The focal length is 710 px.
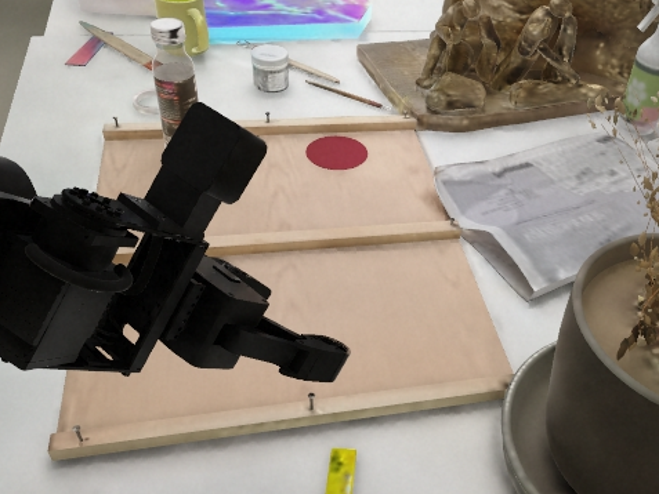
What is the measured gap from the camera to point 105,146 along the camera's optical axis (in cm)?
109.0

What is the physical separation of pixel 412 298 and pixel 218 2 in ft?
2.756

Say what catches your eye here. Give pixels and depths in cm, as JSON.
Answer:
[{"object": "colourful irregular slab", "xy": [239, 7], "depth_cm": 141.5}]

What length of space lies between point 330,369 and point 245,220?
1.483 ft

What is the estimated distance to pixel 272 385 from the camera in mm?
751

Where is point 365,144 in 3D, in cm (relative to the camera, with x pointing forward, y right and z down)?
(110.7, 5.9, -15.6)

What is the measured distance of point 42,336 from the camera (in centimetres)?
40.3

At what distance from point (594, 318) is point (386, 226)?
1.294 ft

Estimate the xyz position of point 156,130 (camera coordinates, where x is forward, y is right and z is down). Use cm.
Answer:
(109.9, -24.2, -16.7)

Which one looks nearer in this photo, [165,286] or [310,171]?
[165,286]

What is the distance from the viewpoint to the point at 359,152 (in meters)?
1.086

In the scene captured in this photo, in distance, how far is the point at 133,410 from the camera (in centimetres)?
73.1

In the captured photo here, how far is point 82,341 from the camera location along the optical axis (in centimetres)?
43.8

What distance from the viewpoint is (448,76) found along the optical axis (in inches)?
44.23

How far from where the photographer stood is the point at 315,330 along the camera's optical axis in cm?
81.0

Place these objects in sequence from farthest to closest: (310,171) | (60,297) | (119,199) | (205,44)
(205,44) → (310,171) → (119,199) → (60,297)

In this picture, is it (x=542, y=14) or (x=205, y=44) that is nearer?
(x=542, y=14)

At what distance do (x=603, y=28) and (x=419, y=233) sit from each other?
1.900ft
